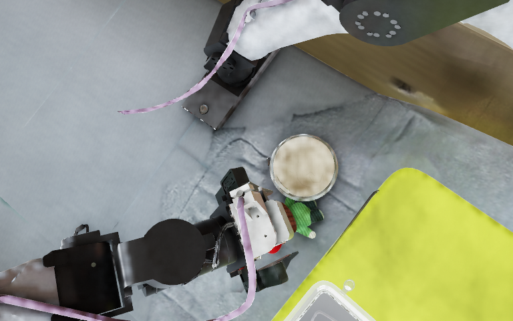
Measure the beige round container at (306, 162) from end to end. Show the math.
Real size ≈ 10.3 cm
Endpoints: (279, 191), (327, 143)
Size in pixels = sqrt((327 - 279)^2 + (191 - 143)^2) = 68 px
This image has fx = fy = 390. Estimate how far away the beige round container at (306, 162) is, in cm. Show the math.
Distance = focal length * real size / size in pixels = 390 * 10.3 / 68 = 59.1 cm
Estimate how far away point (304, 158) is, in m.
0.579
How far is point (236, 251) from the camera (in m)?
0.433
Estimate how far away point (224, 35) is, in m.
0.483
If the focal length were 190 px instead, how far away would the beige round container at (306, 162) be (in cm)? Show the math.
Distance = focal length * real size / size in pixels = 190 * 10.3 / 68 = 28.8 cm
